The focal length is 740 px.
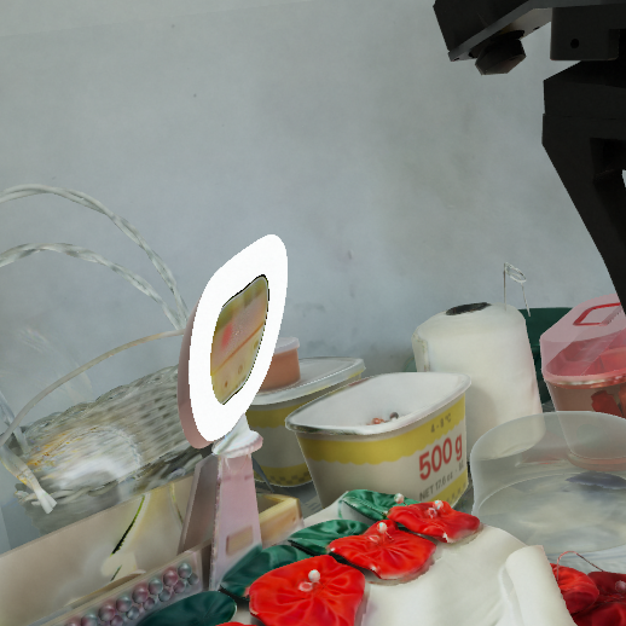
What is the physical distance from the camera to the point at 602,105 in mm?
187

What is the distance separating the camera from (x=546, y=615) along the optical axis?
36.5cm

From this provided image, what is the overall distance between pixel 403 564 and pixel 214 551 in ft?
0.337

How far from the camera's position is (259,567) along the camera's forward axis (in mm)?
418

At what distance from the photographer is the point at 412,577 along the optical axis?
0.409m

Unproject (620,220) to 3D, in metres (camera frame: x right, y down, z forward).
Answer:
(0.087, -0.026, 0.206)

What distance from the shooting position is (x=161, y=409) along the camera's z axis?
0.550 m

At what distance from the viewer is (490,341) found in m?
0.597

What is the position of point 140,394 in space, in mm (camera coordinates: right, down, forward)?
(-124, 58, 541)

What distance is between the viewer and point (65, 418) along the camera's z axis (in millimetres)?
527

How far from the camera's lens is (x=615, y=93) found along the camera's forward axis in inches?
7.23
